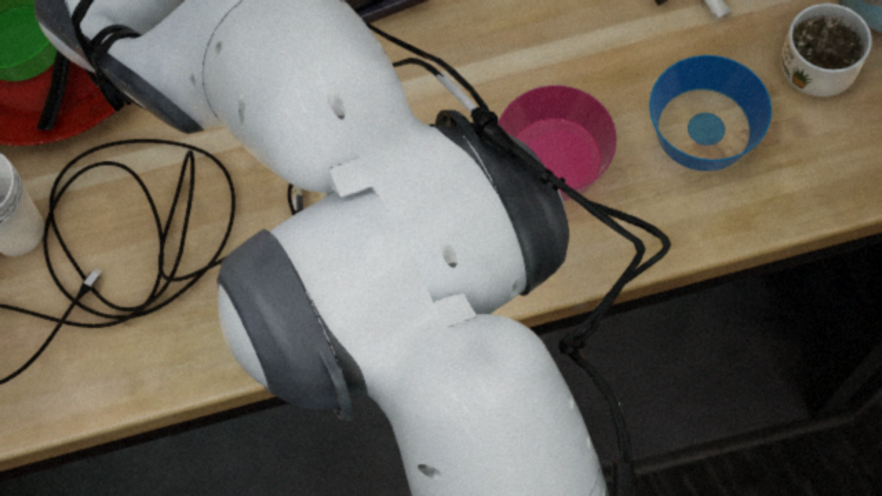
Is the small white container located at (x=793, y=61) more than 0.03 meters in width?
Yes.
What's the distance between the black serving spoon located at (x=50, y=121) and the small white container located at (x=793, y=61)? Measure in m.
~0.76 meters.
